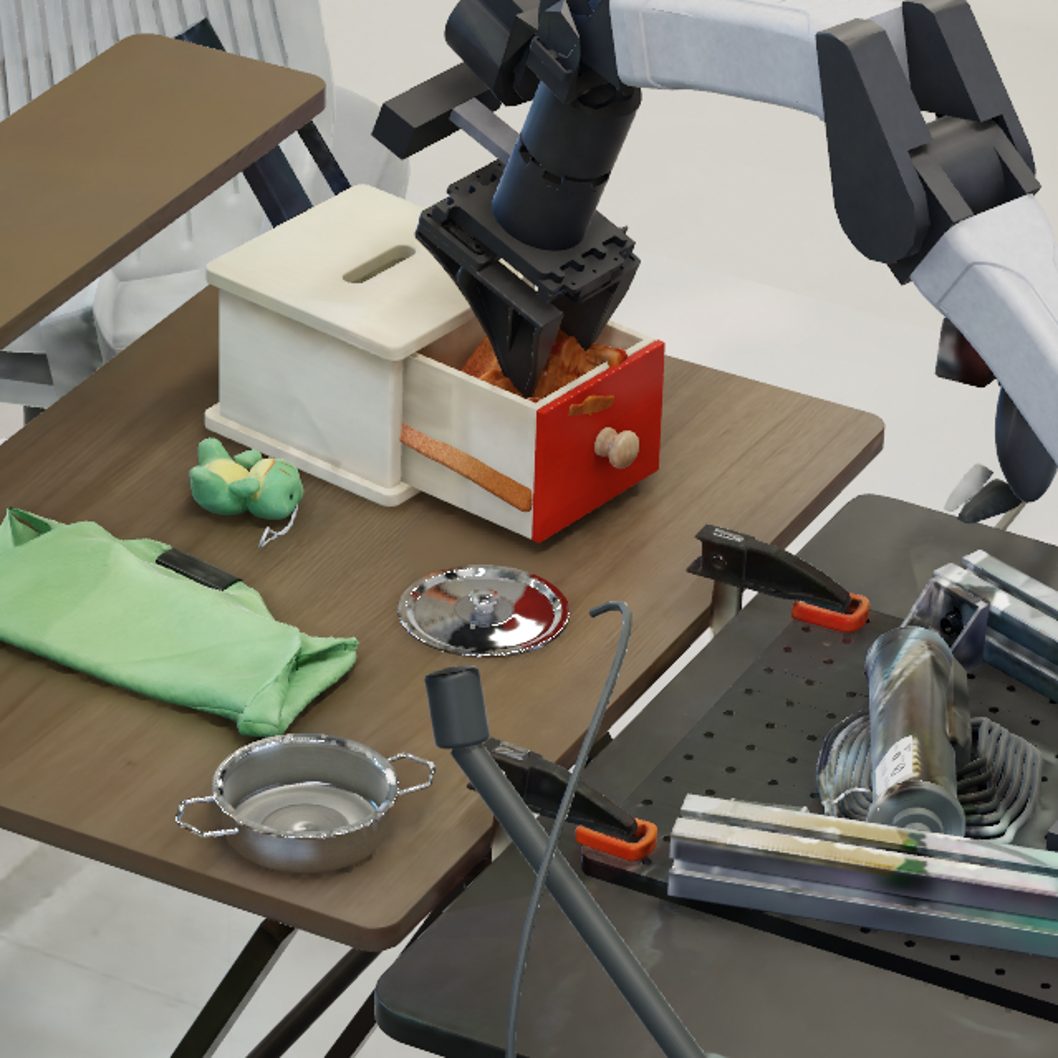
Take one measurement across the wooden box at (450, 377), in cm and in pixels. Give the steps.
Physical span ≈ 29.2 cm
Edge pixels: (205, 270), (658, 468)
Span in the image = √((658 - 205)² + (468 - 270)²) = 494 px
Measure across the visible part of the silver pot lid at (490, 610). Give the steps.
Physical span ≈ 9.8 cm
Edge pixels: (397, 610), (569, 610)
Span in the image = 569 - 397 = 172 px
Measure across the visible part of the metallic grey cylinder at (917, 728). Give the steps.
Physical span ≈ 10.4 cm
Edge pixels: (848, 717), (1034, 747)
Span in the image = √((1034 - 848)² + (747 - 717)²) = 188 px
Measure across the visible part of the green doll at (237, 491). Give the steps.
Physical span ≈ 6.8 cm
Edge pixels: (190, 476), (296, 511)
Span in the image = √((296 - 190)² + (511 - 476)²) = 112 px
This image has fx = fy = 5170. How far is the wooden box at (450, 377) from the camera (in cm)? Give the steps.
Distance from the camera = focal length · physical span / span in the image = 5170 · 29.2 / 494 = 305.6 cm
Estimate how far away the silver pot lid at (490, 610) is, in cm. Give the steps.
Distance from the camera = focal length · physical span / span in the image = 5170 · 9.8 / 172 = 294.6 cm
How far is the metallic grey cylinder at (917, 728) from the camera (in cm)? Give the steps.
Distance from the camera = focal length · physical span / span in the image = 5170 · 10.4 / 188 = 286.0 cm
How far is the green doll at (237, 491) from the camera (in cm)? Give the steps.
Distance from the camera = focal length · physical span / span in the image = 5170 · 6.8 / 112 = 313.9 cm
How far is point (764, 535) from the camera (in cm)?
303.8
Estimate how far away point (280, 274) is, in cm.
305.8
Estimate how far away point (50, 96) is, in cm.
321.4
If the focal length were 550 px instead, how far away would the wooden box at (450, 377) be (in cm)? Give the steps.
Distance from the camera = focal length · physical span / span in the image = 550 · 29.2 / 494 = 32.5 cm
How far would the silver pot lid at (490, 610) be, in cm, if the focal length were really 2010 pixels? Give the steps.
Distance from the camera = focal length · physical span / span in the image = 2010 · 9.8 / 172 = 114.5 cm
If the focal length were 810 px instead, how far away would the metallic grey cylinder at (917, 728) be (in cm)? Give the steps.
Distance from the camera = focal length · physical span / span in the image = 810 · 10.4 / 188 = 44.8 cm
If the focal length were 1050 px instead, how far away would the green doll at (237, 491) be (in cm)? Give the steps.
Distance from the camera = focal length · physical span / span in the image = 1050 · 6.8 / 112 = 63.8 cm
